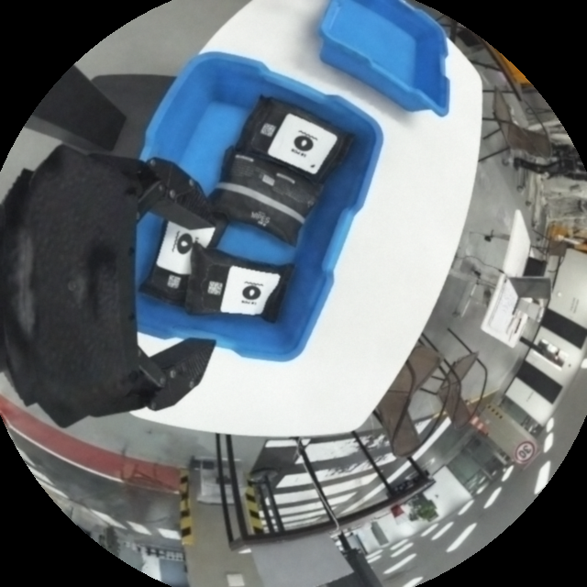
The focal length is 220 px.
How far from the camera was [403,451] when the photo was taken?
0.883 meters

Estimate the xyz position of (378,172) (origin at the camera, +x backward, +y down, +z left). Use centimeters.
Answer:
(-28.9, -18.9, -13.3)

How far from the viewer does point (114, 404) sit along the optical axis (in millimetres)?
64

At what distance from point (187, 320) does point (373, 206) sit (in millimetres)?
309

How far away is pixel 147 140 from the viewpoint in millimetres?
140

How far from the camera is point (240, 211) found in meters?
0.225

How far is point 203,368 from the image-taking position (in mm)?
146

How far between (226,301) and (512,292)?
4.085 feet

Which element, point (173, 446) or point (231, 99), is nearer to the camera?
point (231, 99)

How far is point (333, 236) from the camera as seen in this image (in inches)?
9.17

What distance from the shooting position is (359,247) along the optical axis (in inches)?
12.75

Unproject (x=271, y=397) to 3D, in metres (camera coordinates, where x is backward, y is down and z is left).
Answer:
(-0.380, 0.196, 0.042)

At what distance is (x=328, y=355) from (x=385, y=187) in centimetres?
30.4

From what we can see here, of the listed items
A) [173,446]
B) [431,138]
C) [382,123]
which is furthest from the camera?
[173,446]

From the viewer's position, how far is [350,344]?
387 millimetres

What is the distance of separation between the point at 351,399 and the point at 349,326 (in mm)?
206

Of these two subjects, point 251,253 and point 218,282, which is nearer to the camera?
point 218,282
